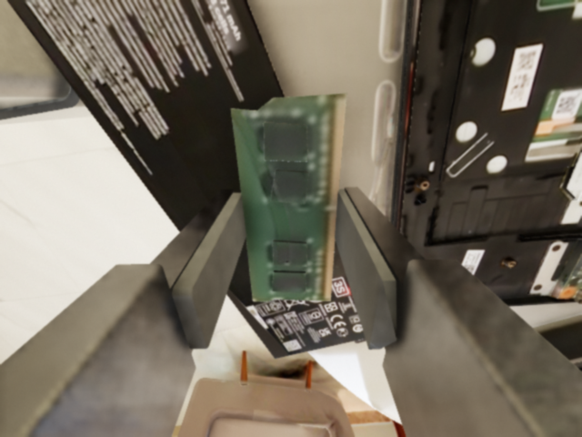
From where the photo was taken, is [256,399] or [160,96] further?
[256,399]

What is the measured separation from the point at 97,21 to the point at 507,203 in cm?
20.6

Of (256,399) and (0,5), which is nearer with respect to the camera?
(0,5)

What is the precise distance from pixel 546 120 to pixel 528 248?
0.073 metres

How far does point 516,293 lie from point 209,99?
0.704 feet

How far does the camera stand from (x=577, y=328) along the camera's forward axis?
0.552 feet

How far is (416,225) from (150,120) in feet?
0.475

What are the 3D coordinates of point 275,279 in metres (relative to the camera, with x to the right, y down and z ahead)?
(-0.005, 0.022, 0.083)

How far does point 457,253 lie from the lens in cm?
13.9

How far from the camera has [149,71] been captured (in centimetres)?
10.1

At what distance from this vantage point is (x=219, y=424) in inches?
46.63

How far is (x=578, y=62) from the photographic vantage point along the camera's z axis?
0.095 metres

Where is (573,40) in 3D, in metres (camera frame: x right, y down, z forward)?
(0.110, -0.069, 0.092)

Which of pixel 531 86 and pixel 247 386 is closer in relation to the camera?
pixel 531 86

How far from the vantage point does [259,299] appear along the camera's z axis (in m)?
0.089

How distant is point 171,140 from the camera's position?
11.4 centimetres

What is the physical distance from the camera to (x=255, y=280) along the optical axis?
0.085 m
